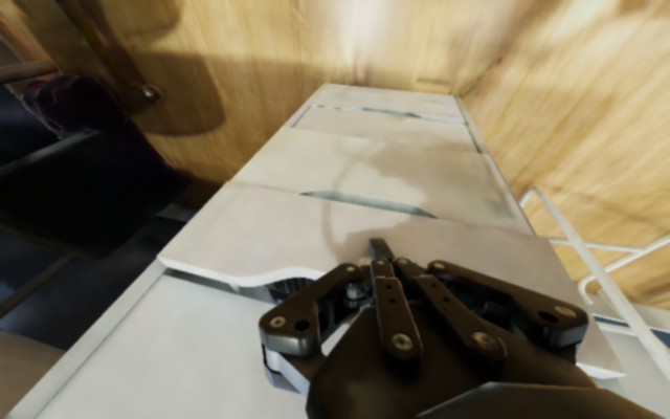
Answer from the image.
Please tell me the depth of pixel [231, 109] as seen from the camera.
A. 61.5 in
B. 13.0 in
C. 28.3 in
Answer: C
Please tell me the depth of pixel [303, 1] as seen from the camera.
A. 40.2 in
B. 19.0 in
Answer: B
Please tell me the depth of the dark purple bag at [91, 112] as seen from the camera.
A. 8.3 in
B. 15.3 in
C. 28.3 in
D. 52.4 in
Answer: C
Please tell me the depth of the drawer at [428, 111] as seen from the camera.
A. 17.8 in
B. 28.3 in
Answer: A
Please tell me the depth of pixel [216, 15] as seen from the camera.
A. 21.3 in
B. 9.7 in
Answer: A
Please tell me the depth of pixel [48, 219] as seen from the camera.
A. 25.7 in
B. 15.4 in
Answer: A
